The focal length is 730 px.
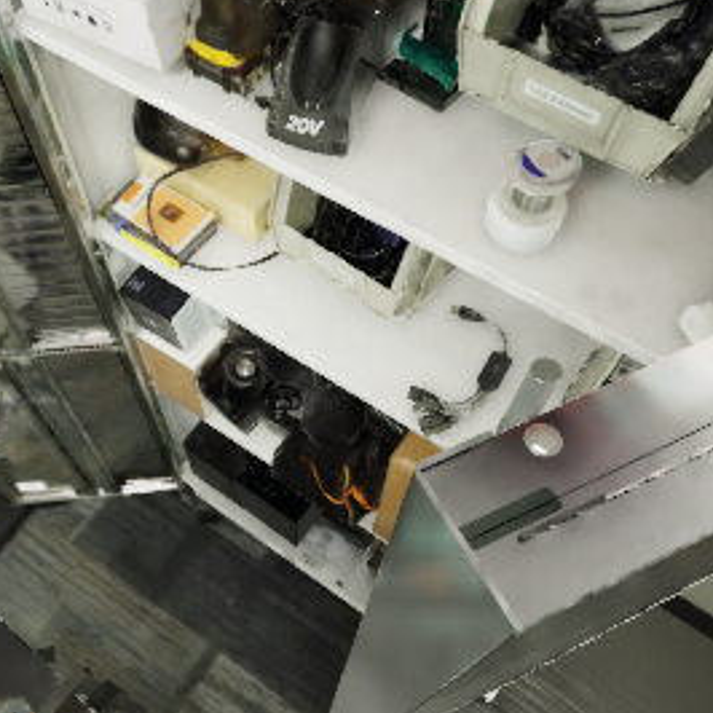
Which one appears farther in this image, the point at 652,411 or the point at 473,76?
the point at 473,76

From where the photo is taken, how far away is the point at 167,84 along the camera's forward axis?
0.739 metres

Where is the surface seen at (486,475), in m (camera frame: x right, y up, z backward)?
(0.019, -0.018, -0.108)

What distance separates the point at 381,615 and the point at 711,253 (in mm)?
590

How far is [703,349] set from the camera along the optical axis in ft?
0.401

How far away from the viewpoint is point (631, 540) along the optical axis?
0.104m

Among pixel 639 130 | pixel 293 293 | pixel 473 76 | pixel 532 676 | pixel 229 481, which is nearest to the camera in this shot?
pixel 639 130

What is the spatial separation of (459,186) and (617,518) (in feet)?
1.991

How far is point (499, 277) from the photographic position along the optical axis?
2.088 ft

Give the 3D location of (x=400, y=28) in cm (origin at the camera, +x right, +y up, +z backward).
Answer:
(3.8, 30.7, -73.7)

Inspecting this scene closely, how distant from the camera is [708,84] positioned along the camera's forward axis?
0.585m

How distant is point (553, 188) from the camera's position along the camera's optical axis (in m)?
0.600

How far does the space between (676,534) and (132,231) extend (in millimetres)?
1009

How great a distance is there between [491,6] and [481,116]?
0.356 ft

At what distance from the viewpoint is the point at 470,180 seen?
0.690 metres

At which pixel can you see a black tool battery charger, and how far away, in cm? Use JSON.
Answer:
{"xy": [301, 119], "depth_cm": 68.7}

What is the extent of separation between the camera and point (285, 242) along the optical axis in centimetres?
97.6

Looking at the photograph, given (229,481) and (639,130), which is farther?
(229,481)

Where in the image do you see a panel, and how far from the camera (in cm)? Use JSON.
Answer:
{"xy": [628, 510], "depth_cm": 10.7}
